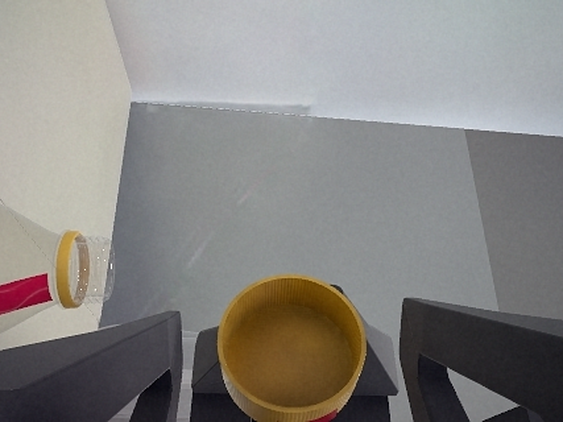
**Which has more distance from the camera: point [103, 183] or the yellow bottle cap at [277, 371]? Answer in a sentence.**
Out of the yellow bottle cap at [277, 371] and point [103, 183], the one further from the camera is point [103, 183].

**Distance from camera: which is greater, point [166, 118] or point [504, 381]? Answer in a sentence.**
Between point [166, 118] and point [504, 381], the object deeper in the scene is point [166, 118].

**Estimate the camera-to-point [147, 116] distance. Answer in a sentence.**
Point [147, 116] appears at a camera distance of 1.010 metres.

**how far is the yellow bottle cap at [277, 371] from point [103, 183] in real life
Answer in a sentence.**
The vector from point [103, 183] to the yellow bottle cap at [277, 371] has a length of 0.710 metres.

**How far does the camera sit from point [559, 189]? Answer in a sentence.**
The distance from the camera to point [559, 189] is 1.073 metres.

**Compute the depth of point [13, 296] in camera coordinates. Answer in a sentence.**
The camera sees point [13, 296] at a depth of 0.212 metres.

